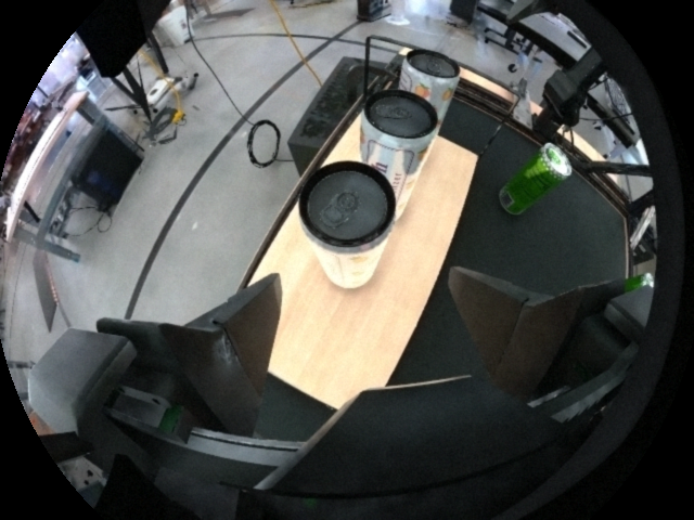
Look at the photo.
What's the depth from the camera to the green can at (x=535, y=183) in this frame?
25.5 centimetres
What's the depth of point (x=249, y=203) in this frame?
128.7 centimetres
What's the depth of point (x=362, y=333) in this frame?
26.3 centimetres
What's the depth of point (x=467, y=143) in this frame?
37.8 centimetres
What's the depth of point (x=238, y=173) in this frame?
134.1 centimetres
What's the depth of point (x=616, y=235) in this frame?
33.0 centimetres
